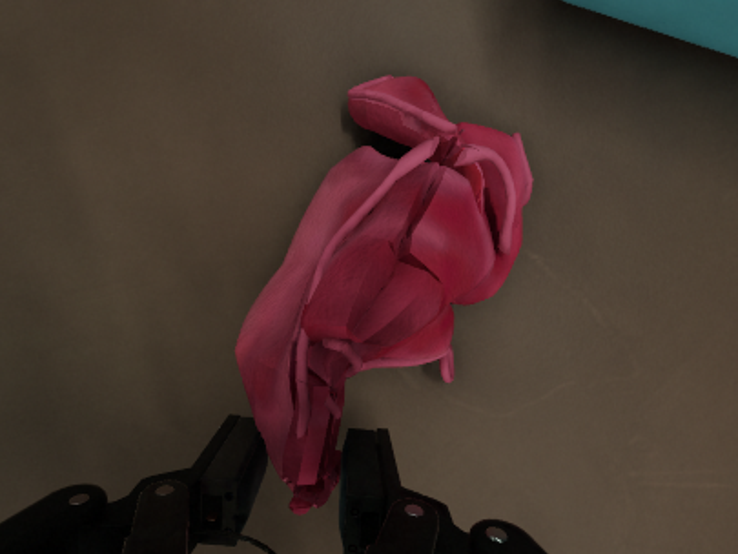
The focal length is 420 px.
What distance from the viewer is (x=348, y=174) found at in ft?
0.596

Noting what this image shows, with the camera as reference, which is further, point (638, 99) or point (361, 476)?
point (638, 99)

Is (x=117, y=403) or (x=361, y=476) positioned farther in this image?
(x=117, y=403)

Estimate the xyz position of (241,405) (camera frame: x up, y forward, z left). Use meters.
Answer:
(-0.066, 0.210, 0.067)

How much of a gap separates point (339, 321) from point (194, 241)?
0.115 metres

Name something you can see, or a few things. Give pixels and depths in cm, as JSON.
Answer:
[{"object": "pink rag", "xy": [359, 288], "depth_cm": 13.0}]

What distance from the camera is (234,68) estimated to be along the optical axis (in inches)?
7.90

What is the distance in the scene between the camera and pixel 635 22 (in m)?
0.204

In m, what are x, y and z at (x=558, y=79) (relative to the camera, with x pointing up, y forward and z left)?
(0.091, 0.209, -0.085)

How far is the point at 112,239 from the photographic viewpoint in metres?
0.202

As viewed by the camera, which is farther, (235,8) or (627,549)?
(627,549)

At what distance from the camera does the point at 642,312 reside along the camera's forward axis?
218mm

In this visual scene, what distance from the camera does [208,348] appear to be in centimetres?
20.8

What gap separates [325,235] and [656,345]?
16.9cm

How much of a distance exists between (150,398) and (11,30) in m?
0.196

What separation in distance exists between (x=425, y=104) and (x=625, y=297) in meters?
0.134

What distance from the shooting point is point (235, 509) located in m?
0.116

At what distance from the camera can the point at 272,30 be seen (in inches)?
7.90
